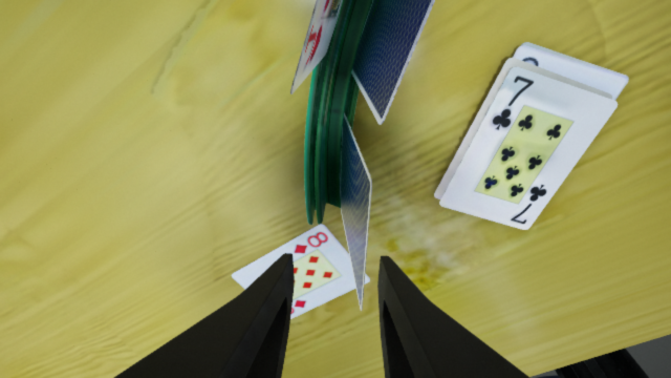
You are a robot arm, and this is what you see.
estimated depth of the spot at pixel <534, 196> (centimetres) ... 20.3
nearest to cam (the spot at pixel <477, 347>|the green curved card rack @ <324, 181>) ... spot at pixel <477, 347>
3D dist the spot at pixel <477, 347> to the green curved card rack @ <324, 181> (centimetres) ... 13.5
